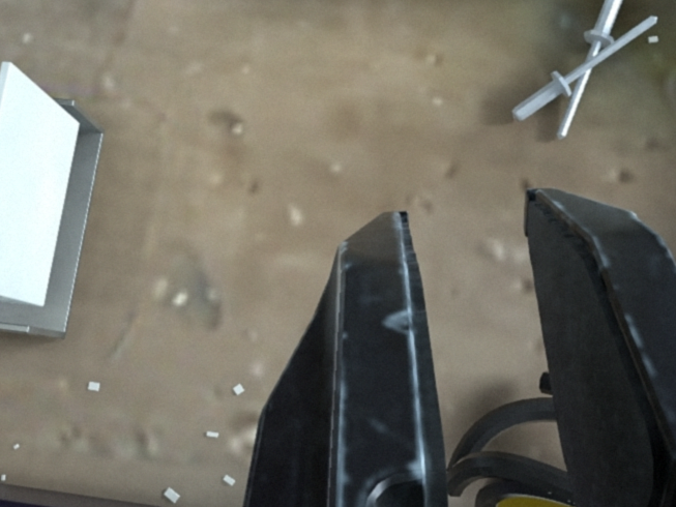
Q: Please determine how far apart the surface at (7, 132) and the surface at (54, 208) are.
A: 2.7 centimeters.
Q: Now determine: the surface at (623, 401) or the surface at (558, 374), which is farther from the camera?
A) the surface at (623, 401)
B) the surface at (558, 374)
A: B)
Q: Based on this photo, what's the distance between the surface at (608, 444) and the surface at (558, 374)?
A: 2.0 centimeters.
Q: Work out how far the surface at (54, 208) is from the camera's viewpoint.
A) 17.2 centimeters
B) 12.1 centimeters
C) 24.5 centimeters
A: A)
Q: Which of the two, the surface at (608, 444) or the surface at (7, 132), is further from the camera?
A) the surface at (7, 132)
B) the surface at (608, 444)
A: A)
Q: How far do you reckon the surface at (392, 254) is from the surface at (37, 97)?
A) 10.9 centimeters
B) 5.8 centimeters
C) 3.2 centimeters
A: A)
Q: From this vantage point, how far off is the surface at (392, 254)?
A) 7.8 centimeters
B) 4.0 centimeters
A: A)
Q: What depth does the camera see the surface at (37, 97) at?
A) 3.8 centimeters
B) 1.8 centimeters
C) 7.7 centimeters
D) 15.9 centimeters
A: D)
